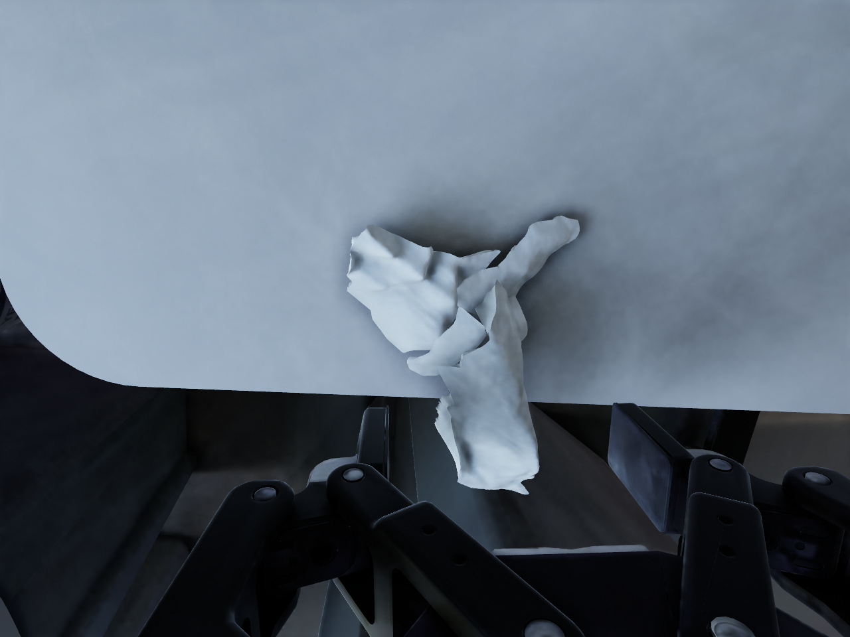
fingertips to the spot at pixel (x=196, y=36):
15.0 cm.
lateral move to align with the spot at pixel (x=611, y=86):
Right by 3.7 cm.
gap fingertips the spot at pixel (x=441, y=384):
2.5 cm.
